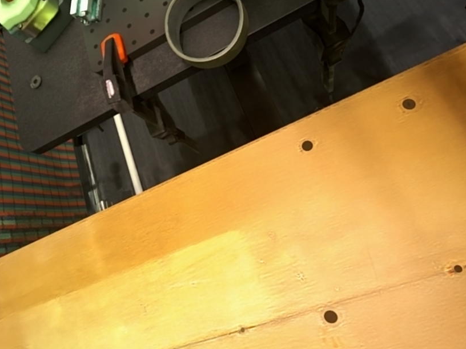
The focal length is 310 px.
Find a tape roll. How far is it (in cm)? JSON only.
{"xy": [174, 18], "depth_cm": 33.2}
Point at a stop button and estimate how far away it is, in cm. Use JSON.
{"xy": [34, 8], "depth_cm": 39.2}
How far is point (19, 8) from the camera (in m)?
0.386
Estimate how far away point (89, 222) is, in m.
0.335
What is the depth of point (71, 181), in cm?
118.9
